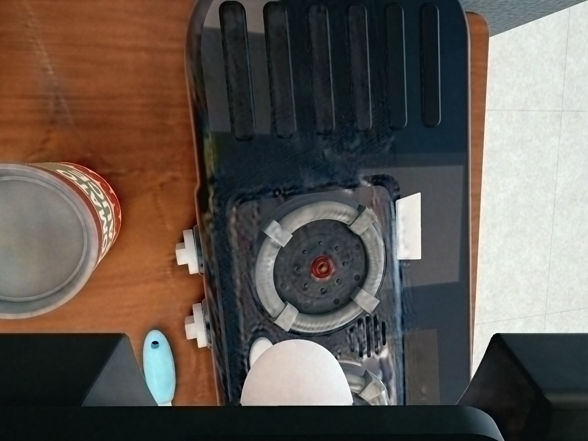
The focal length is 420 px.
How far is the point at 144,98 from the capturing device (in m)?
0.254

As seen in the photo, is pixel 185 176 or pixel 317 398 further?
pixel 185 176

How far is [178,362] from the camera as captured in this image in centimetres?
28.4

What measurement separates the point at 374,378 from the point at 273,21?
0.723 ft

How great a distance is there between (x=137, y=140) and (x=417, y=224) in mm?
183

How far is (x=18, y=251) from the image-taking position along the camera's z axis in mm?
181

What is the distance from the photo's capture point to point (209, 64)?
0.220 m

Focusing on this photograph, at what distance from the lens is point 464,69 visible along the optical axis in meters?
0.260

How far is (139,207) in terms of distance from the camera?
0.262 metres

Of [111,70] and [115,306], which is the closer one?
[111,70]

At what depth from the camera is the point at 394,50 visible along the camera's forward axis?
0.244m

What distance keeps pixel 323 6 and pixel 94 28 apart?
0.132m

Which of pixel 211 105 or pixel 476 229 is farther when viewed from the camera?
pixel 476 229

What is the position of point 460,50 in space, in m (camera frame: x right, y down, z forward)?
(0.102, -0.104, 0.257)

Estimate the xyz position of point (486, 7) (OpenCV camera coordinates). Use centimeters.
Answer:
(15.5, -17.1, 33.7)

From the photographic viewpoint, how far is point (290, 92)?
0.232m

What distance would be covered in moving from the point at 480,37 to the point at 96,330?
33.5 centimetres

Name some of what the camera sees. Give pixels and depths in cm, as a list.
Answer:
- spatula [157,360]: 26.9 cm
